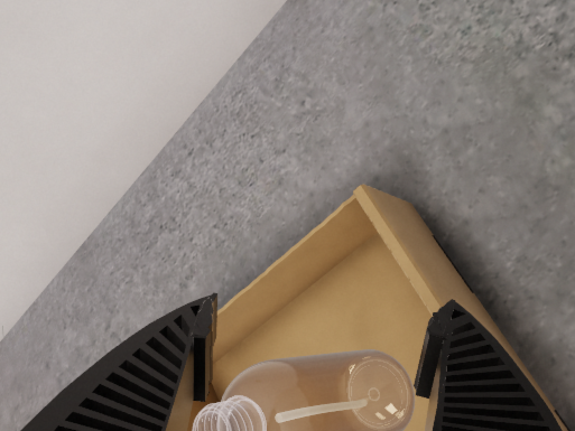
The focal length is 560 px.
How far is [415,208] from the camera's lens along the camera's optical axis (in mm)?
256

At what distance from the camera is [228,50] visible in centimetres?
32.8

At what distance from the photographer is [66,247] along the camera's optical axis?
0.394 meters

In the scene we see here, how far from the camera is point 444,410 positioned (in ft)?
0.279

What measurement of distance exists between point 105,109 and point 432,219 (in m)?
0.190

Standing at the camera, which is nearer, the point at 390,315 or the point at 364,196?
the point at 364,196

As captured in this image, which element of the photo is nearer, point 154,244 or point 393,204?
point 393,204

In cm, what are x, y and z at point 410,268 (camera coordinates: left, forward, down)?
(-4.4, 20.2, 1.9)

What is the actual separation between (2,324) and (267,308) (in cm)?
25.5

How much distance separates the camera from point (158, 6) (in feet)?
0.931

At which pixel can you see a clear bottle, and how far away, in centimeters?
(293,423), 17.1 centimeters

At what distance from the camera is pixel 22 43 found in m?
0.264

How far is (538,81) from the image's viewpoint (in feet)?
0.761

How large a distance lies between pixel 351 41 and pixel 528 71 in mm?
92

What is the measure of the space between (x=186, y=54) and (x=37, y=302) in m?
0.226

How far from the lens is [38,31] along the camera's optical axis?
0.264 metres

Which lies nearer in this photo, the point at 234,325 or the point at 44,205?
the point at 234,325

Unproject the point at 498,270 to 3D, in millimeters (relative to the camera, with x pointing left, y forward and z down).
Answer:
(-86, 231, 23)
